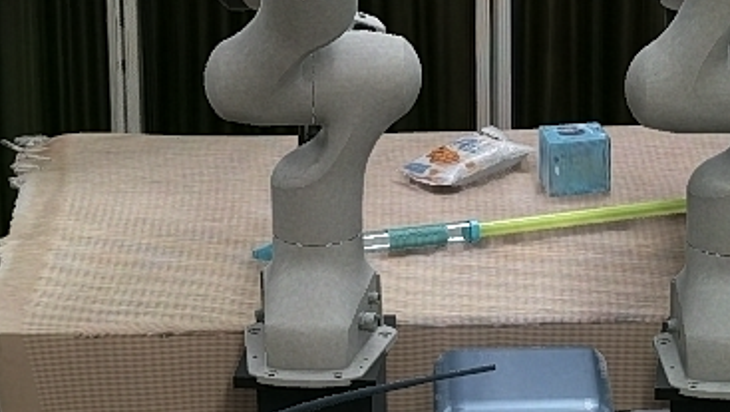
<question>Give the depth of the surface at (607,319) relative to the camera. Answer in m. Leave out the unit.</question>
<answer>4.13</answer>
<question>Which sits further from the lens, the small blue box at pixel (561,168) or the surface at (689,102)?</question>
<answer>small blue box at pixel (561,168)</answer>
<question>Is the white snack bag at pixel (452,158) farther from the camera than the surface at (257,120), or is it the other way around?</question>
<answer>white snack bag at pixel (452,158)</answer>
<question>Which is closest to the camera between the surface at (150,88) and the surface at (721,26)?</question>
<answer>surface at (721,26)</answer>
